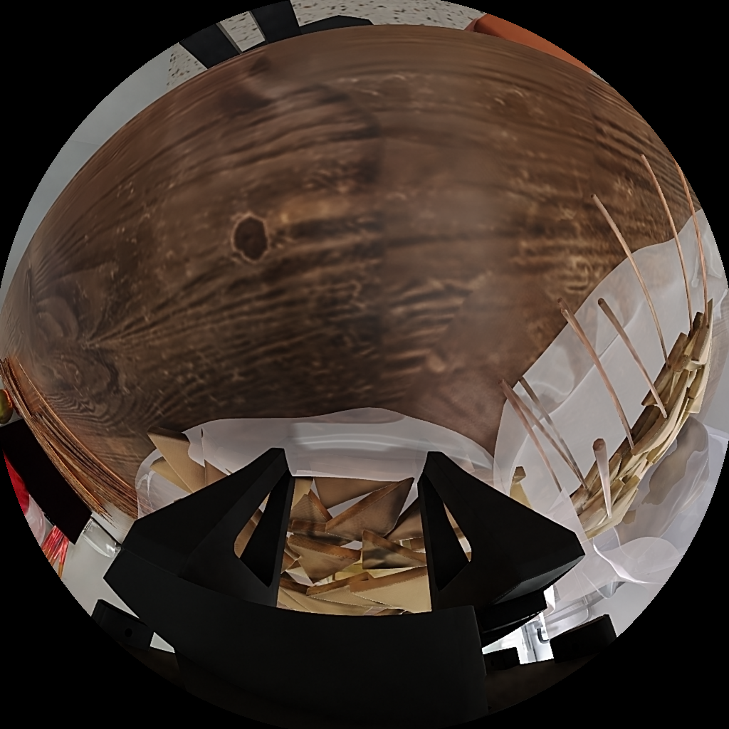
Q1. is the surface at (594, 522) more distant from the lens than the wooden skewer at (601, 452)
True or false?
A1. true

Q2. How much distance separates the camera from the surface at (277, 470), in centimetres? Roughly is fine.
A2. 8 centimetres

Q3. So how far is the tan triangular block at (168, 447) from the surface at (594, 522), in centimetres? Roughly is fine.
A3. 26 centimetres

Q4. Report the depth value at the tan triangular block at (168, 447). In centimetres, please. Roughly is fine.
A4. 10 centimetres

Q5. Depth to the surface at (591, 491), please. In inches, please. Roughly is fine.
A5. 4 inches

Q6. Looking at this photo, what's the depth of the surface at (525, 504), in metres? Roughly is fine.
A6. 0.10 metres

